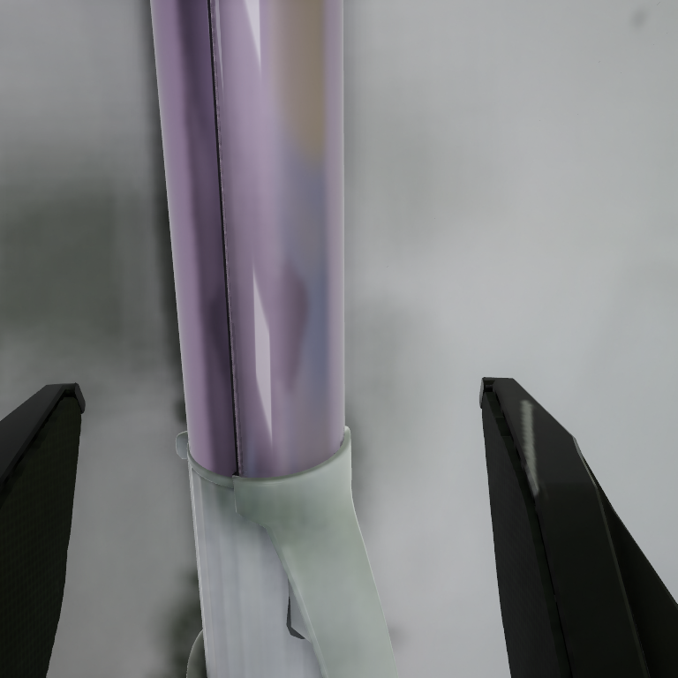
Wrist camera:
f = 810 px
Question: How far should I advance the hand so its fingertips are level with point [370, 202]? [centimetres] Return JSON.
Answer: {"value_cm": 4.9}

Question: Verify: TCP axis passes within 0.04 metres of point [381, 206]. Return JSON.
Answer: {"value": true}

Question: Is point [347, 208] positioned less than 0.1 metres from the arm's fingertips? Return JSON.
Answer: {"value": true}

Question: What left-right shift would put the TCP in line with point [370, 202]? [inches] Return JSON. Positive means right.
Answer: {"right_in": 0.6}

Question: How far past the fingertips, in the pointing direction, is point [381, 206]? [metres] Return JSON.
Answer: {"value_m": 0.049}

